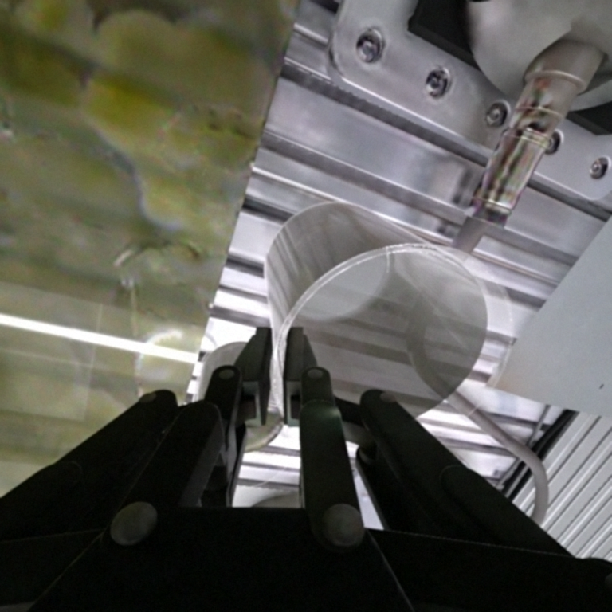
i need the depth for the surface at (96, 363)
25.8 cm

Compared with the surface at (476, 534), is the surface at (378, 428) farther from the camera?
yes

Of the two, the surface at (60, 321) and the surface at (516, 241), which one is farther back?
the surface at (516, 241)

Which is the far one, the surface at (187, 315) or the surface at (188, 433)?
the surface at (187, 315)

